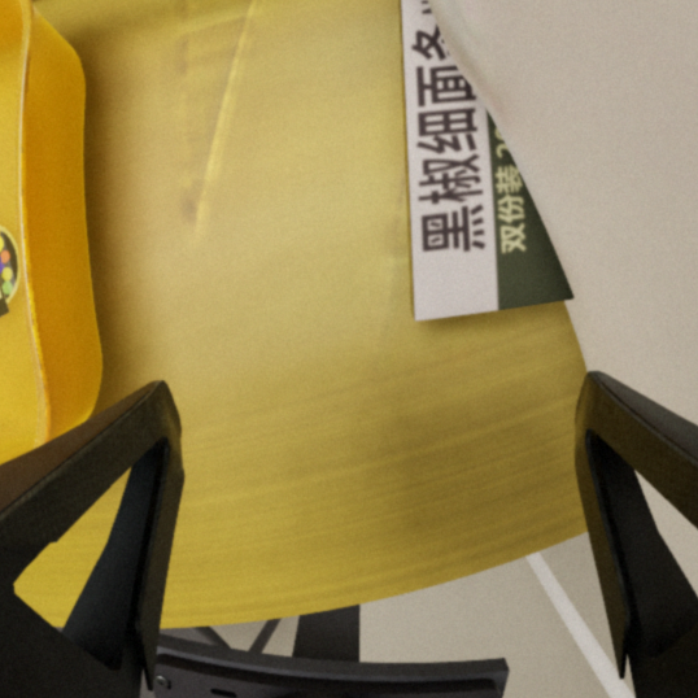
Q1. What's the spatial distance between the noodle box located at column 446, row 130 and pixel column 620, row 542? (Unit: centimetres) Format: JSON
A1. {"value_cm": 14.9}

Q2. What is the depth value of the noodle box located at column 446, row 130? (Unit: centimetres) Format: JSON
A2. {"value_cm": 16.9}

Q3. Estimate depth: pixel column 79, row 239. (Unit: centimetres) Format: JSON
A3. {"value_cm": 20.7}

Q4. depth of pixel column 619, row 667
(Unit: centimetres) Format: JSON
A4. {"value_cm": 7.4}

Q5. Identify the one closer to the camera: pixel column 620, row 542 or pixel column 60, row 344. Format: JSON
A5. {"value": "pixel column 620, row 542"}

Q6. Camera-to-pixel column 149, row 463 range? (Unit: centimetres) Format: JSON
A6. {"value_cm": 9.7}

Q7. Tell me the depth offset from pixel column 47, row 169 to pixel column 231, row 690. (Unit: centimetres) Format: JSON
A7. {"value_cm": 6.9}

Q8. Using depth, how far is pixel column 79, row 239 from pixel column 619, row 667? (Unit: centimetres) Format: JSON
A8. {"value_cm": 24.4}

